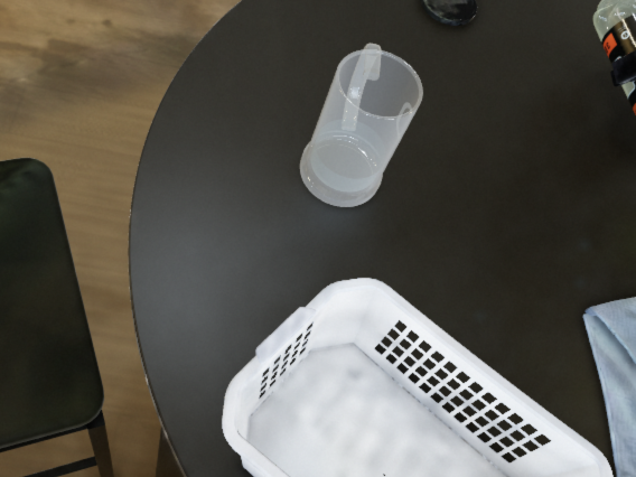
Distance from camera: which is greater, the black chair or the clear mug?
black chair

Distance between the clear mug at (377,112) and the black chair at (25,329) please
Measure in cm. Round it. Number only.
55

I'm wondering whether the clear mug is less wide than 20 centimeters.
yes

How big is the clear mug along its longest side in cm? Round it. Number only.
17

